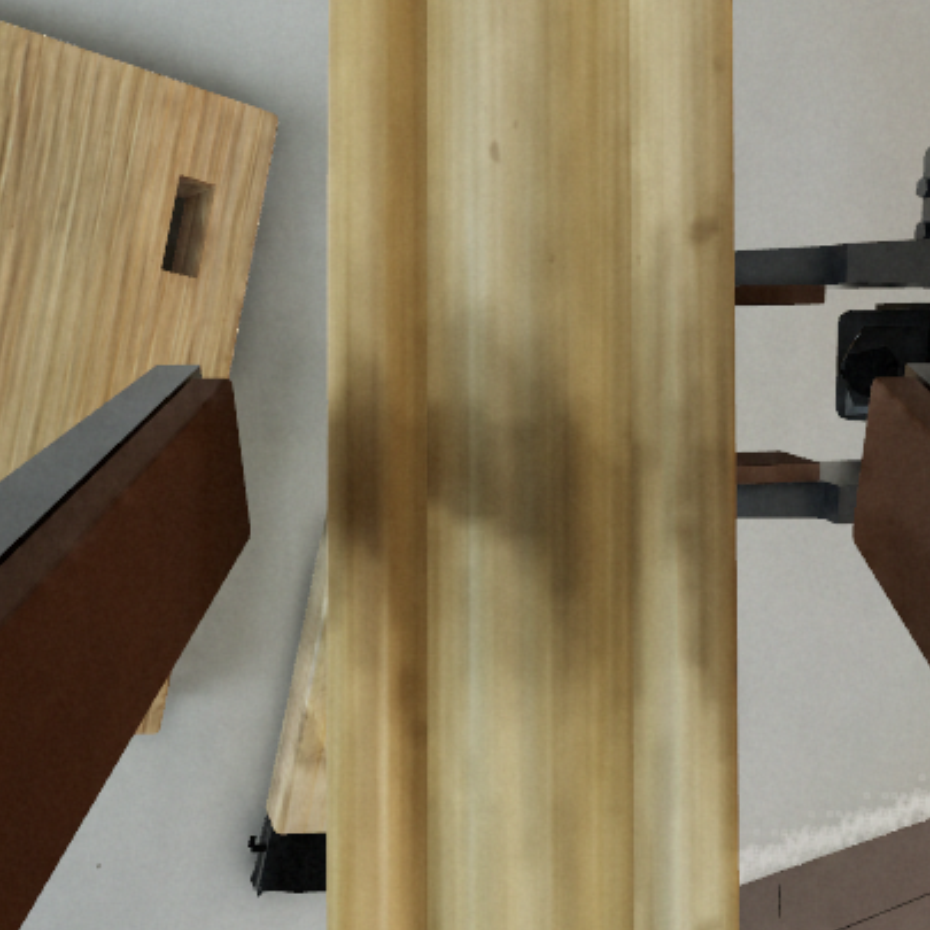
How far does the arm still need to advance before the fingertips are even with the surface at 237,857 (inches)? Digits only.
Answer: 9.0
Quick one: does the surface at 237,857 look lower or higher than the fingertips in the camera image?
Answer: lower
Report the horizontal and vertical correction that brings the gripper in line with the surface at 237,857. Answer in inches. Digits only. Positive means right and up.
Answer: [-4.8, -11.1]
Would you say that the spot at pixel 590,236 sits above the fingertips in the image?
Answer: yes
